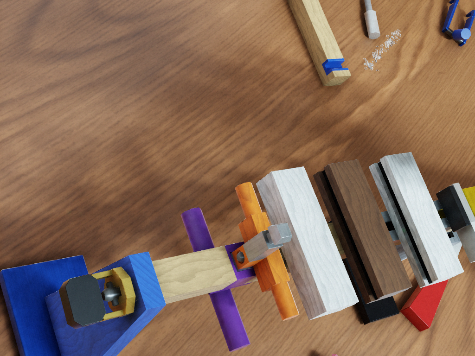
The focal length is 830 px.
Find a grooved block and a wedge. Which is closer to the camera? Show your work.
Grooved block: pixel (417, 202), depth: about 61.9 cm
Wedge: pixel (421, 299), depth: about 78.5 cm
Compare the depths: 61.9 < 78.5
Closer: grooved block
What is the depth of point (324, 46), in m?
0.86
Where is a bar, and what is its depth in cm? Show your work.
Location: (330, 67)
Opposite edges: (306, 45), (332, 34)
Span in the image = sqrt((332 - 306)^2 + (45 - 34)^2) = 28 px
True span: about 3.0 cm
Depth = focal length * true span / span in the image = 830 * 3.0 / 28 = 88.9 cm
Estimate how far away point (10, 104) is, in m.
0.66
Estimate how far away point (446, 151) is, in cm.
92.6
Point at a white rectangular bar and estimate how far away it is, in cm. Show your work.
Location: (313, 234)
Opposite edges: (277, 170), (334, 312)
Span in the image = sqrt((334 - 277)^2 + (312 - 170)^2) = 153 px
True span: about 10.1 cm
Depth = focal length * true span / span in the image = 830 * 10.1 / 153 = 54.8 cm
